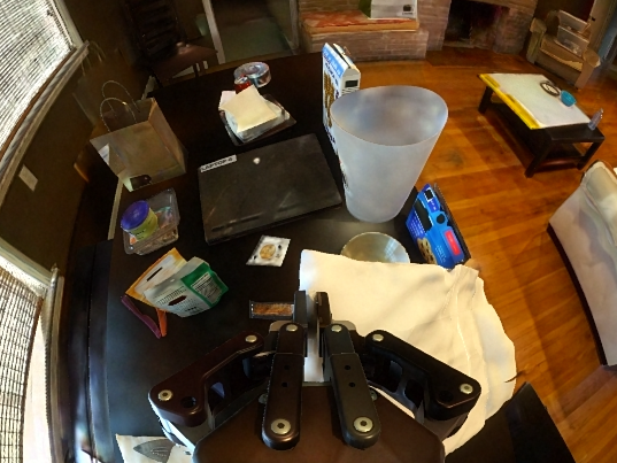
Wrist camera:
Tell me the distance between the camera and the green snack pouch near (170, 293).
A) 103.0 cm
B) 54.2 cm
B
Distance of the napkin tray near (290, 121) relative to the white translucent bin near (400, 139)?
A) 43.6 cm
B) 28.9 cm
A
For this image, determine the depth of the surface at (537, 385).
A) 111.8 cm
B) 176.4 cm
A
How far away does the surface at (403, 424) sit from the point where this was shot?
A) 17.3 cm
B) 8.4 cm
B
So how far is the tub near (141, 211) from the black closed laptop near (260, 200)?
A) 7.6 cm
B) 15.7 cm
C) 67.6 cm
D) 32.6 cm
D
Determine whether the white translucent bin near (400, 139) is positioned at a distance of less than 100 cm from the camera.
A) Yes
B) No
A
